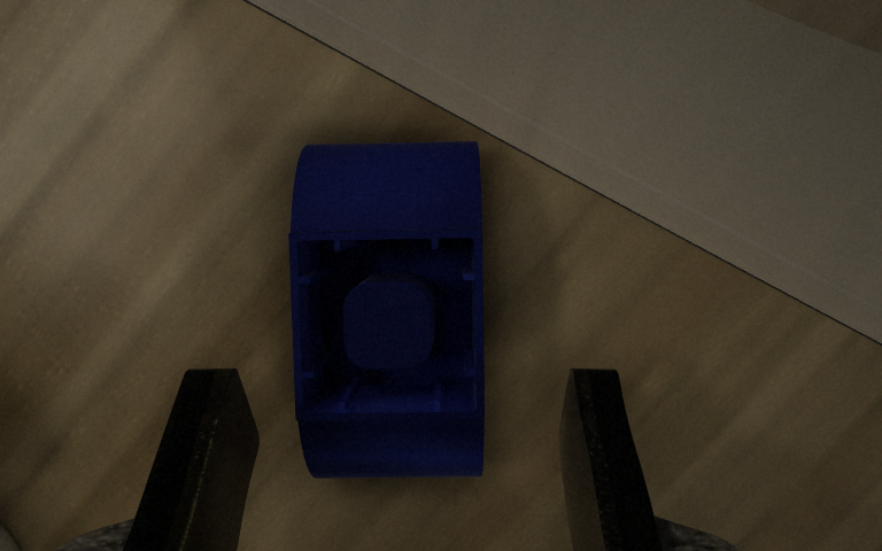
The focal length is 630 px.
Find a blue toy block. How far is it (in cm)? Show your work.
Position in the image: (365, 202)
Edges: (384, 142), (388, 477)
Size in the image = sqrt((388 - 384)^2 + (477 - 142)^2) = 335 px
True size: about 6.0 cm
Distance = focal length * true size / size in the image = 630 * 6.0 / 335 = 11.3 cm
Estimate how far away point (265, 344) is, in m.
0.130
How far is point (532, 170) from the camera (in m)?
0.126
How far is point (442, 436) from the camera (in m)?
0.109
